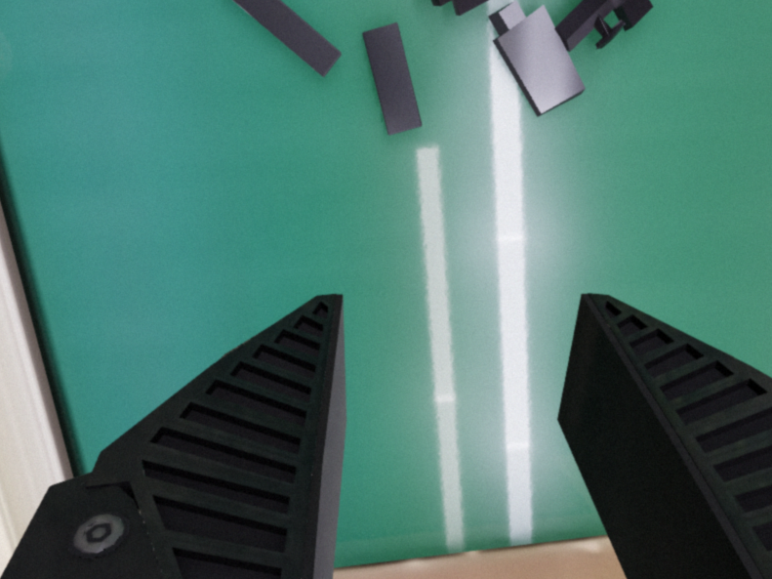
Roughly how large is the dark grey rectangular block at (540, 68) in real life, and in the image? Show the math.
True span ≈ 3.4 cm
Edges: (508, 3), (559, 105)
Apparent span = √((559 − 508)² + (105 − 3)²) = 114 px
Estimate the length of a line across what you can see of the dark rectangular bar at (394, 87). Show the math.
True span ≈ 3.1 cm
Edges: (379, 27), (405, 130)
Apparent span = √((405 − 379)² + (130 − 27)²) = 106 px
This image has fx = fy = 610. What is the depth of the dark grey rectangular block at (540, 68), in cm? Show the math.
Distance from the camera = focal length × true span ÷ apparent span = 610 × 3.4 ÷ 114 = 18.2 cm
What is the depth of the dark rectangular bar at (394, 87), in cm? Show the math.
Distance from the camera = focal length × true span ÷ apparent span = 610 × 3.1 ÷ 106 = 17.8 cm
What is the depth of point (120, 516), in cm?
6.2
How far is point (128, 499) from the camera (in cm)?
6.4
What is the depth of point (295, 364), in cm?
8.6
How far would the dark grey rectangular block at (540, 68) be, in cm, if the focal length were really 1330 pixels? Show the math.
Distance from the camera = focal length × true span ÷ apparent span = 1330 × 3.4 ÷ 114 = 39.7 cm
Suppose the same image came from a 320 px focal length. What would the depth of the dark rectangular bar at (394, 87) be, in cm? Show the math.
Distance from the camera = focal length × true span ÷ apparent span = 320 × 3.1 ÷ 106 = 9.4 cm
